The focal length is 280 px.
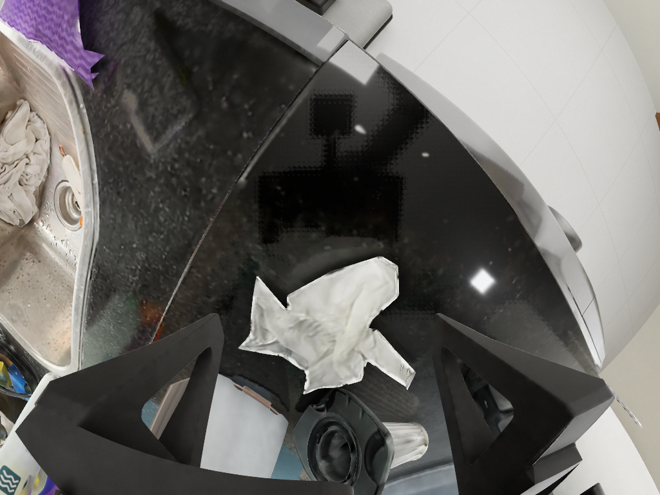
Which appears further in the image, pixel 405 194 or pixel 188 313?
pixel 188 313

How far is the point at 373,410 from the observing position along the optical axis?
0.713ft

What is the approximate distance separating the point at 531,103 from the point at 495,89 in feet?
0.67

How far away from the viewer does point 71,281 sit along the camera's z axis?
38.5 centimetres

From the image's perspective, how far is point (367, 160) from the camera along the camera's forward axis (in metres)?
0.13

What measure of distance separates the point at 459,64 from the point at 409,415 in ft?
3.81

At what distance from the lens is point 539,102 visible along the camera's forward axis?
903mm

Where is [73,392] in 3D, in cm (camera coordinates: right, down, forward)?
(-5.6, 3.1, 3.8)

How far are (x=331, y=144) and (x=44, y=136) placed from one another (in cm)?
54.0

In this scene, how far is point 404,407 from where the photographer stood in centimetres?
21.6

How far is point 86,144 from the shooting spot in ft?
0.44

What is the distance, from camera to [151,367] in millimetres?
60

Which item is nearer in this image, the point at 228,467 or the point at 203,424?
the point at 203,424

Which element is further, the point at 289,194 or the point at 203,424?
the point at 289,194

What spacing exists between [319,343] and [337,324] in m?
0.02

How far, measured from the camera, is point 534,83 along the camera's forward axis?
868 mm

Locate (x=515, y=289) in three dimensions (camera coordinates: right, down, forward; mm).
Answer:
(127, 28, 165)
